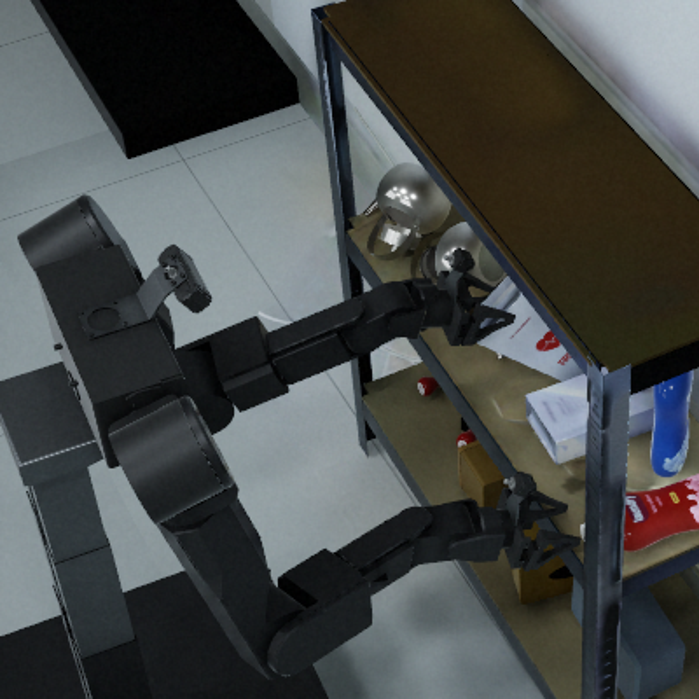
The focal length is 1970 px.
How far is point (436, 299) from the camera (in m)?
2.866
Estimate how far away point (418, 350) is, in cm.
319.0
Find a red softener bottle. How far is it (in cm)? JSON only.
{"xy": [696, 511], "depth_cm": 283.9}
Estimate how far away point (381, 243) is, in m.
3.319
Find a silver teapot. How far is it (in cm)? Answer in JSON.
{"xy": [411, 198], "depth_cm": 324.0}
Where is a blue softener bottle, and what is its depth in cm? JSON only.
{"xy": [673, 430], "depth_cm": 288.4}
